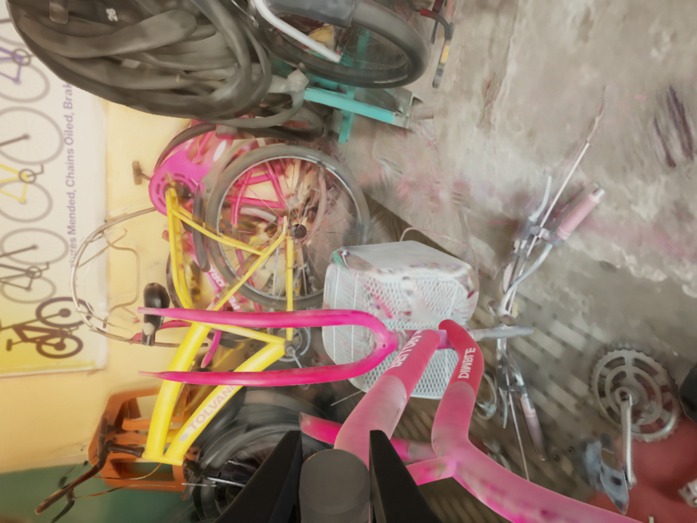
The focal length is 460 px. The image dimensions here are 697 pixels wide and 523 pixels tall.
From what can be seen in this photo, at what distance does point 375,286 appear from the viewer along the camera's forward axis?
2.482ft

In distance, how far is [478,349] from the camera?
24.98 inches

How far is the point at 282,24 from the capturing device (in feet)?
3.440

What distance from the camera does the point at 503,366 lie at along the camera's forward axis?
0.929m

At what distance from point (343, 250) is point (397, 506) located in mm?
830

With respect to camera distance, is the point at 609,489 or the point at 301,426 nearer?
the point at 609,489

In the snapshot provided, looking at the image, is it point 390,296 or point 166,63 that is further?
point 166,63

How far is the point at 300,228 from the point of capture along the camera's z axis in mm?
1447

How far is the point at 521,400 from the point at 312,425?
1.741 ft

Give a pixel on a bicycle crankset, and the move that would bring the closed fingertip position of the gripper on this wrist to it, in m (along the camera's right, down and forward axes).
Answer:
[631,392], offset (0.443, 0.160, 0.603)

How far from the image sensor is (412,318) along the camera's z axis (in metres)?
0.769

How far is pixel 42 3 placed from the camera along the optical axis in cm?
106.6

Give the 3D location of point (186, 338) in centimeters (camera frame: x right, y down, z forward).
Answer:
(-52.2, 25.0, 147.1)

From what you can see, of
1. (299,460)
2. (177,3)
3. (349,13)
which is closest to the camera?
(299,460)

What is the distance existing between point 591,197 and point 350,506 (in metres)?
0.819

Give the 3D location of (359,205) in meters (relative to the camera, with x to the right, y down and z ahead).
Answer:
(0.036, -0.189, 1.548)

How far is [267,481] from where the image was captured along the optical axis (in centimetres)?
7.9

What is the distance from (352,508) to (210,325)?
1466mm

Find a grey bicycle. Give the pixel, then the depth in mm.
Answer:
[403, 34], 1023 mm

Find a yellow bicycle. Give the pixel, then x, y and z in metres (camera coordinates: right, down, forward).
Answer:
(217,238), at (-0.408, -0.073, 1.416)
